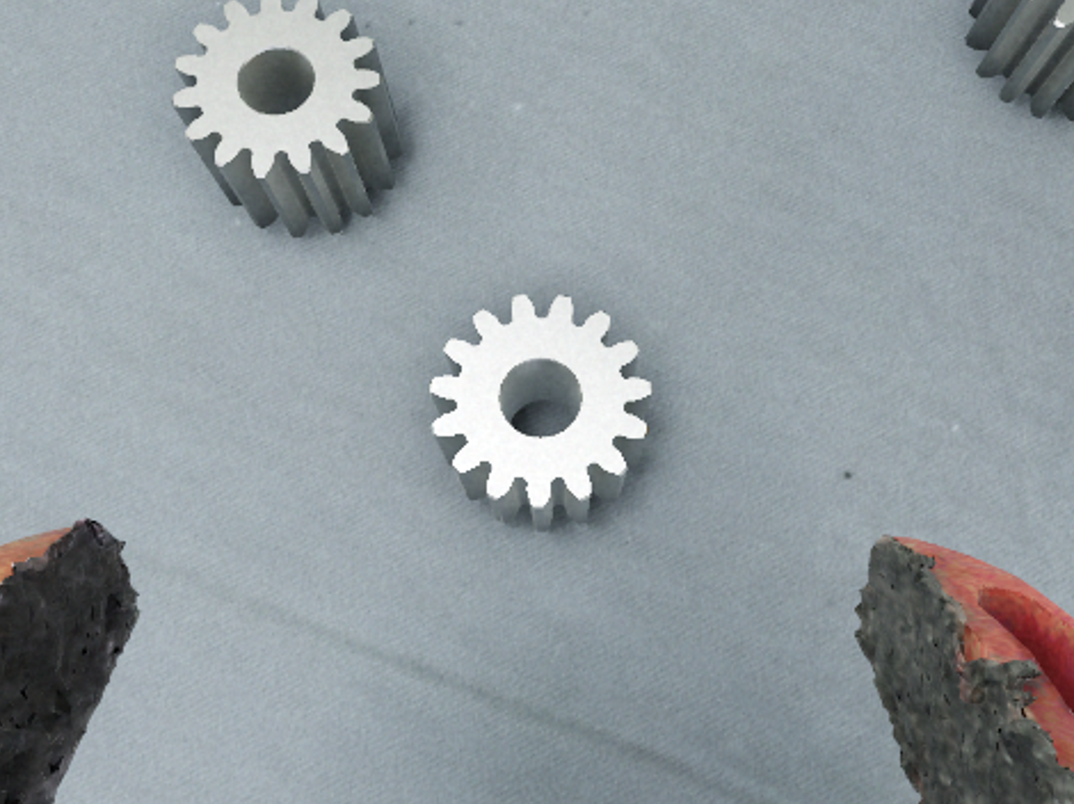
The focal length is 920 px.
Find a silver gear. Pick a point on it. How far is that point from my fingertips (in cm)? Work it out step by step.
Where the fingertips would meet: pixel (503, 605), depth ≈ 7.9 cm
Silver gear: pixel (499, 371), depth ≈ 17.4 cm
Ahead = object depth − fingertip depth = 17.4 − 7.9 = 9.5 cm
Right of the fingertips ≈ -0.7 cm
Down from the fingertips ≈ -3.5 cm
Straight-line distance = √(ahead² + right² + down²) = √(9.5² + (-0.7)² + (-3.5)²) = 10.1 cm
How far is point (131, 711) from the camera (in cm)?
18.8
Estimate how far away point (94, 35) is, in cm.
21.6
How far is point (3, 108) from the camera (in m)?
0.213
